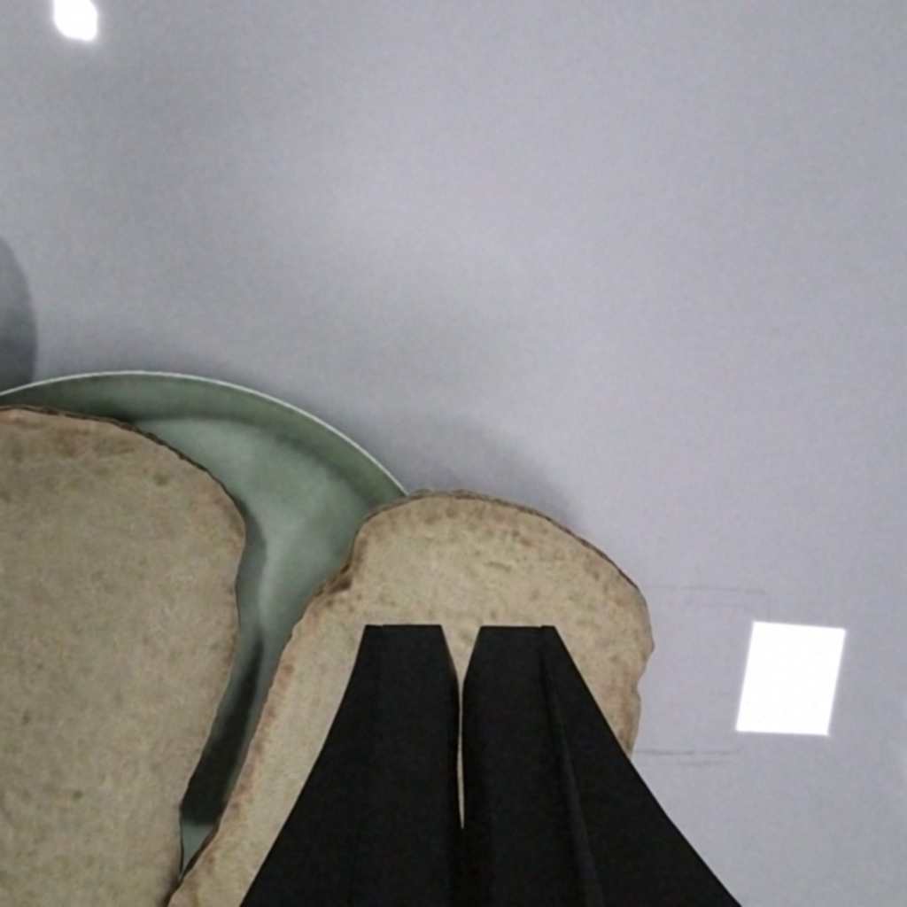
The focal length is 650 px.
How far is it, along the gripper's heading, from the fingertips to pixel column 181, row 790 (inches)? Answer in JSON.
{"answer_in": 1.2}
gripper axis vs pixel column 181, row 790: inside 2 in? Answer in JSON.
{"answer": false}
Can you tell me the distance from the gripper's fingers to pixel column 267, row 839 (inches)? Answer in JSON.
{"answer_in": 4.2}
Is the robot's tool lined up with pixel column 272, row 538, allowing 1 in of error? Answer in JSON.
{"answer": false}
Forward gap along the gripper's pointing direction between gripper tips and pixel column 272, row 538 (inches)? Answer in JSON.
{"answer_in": 3.2}
